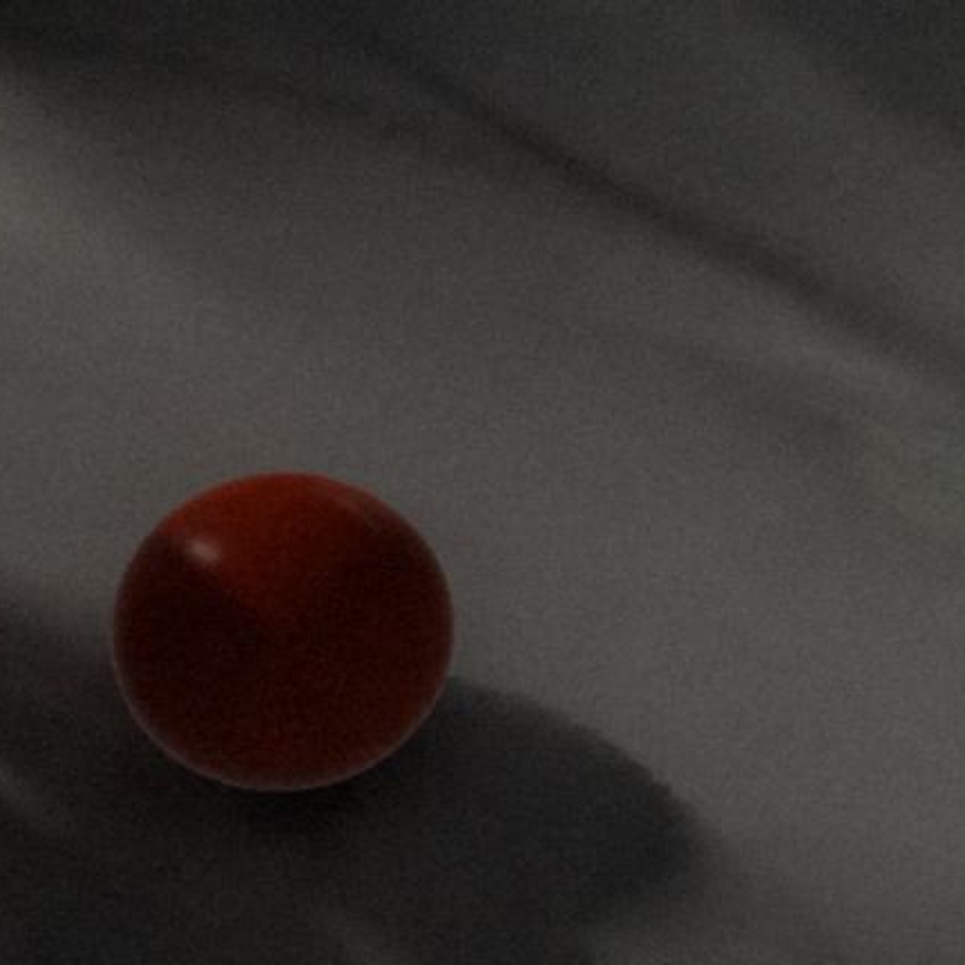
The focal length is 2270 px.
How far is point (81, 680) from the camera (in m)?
0.379
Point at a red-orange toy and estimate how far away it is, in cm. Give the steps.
Position in the image: (325, 597)
Edges: (109, 631), (455, 631)
Size in the image = 455 - 109 = 346 px
True size ≈ 5.2 cm
Distance from the camera = focal length × true size / size in the image = 2270 × 5.2 / 346 = 34.1 cm
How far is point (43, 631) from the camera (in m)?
0.387
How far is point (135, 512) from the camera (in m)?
0.412
